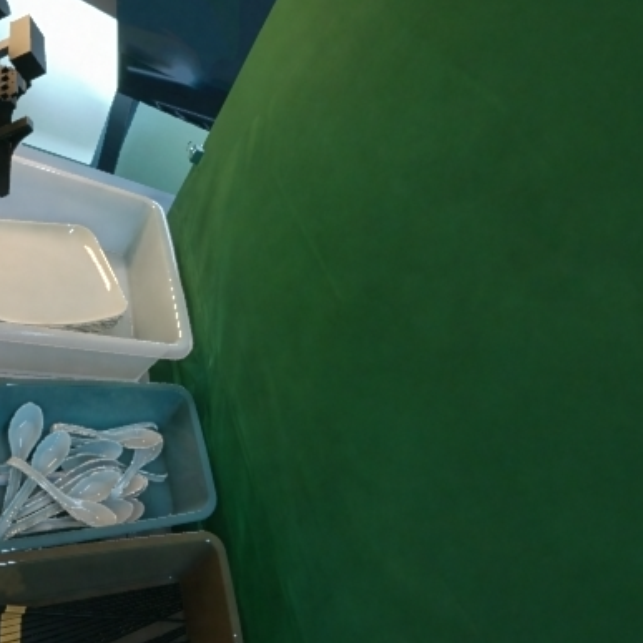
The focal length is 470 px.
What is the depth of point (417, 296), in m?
0.476
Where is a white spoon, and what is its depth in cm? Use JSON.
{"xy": [147, 454], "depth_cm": 76.1}
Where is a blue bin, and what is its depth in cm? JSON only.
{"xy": [97, 412], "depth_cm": 72.4}
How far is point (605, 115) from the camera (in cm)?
35.6
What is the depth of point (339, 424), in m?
0.541
